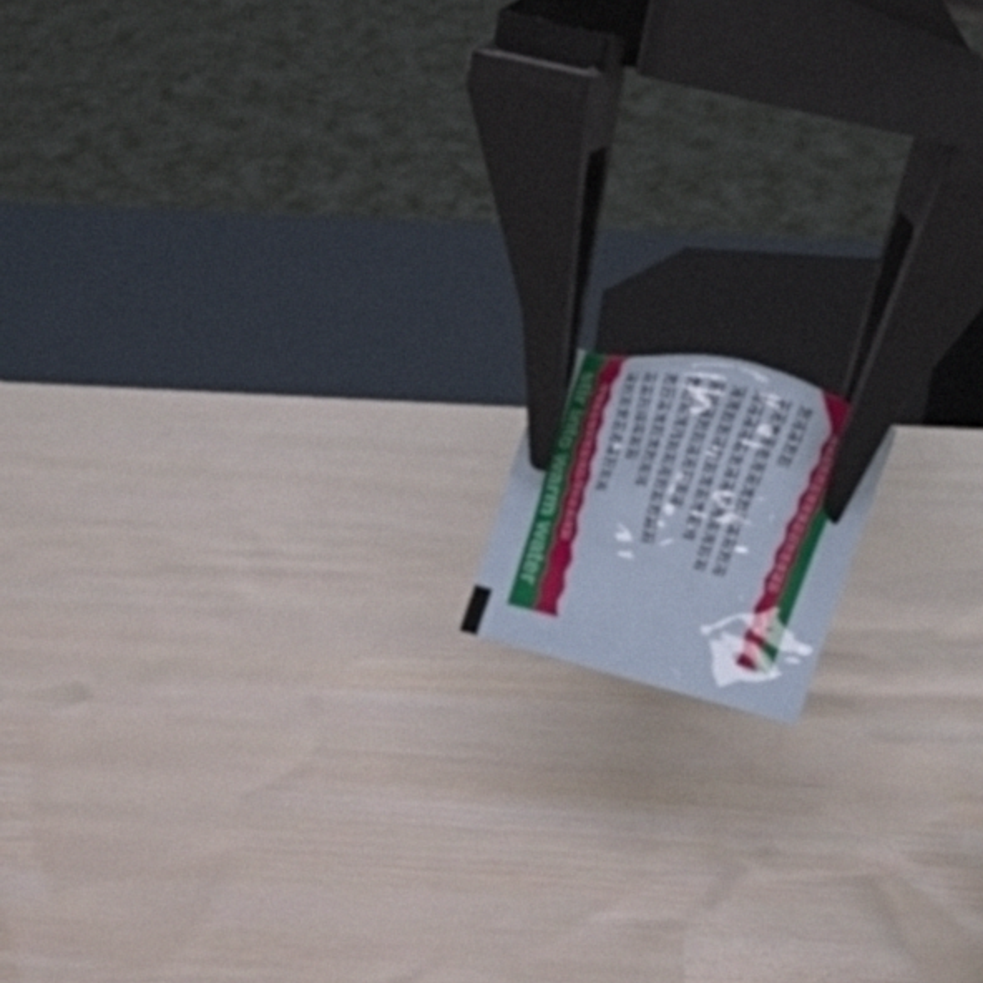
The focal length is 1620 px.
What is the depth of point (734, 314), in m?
1.240
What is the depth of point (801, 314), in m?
1.241
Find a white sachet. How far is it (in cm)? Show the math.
Location: (638, 505)
Endpoints: (511, 466), (846, 575)
Span in pixels = √((846 - 511)² + (575 - 466)²) = 352 px
Real span ≈ 6.8 cm
Depth = focal length × real span / span in pixels = 1620 × 6.8 / 352 = 31.3 cm
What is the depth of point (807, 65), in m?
0.256
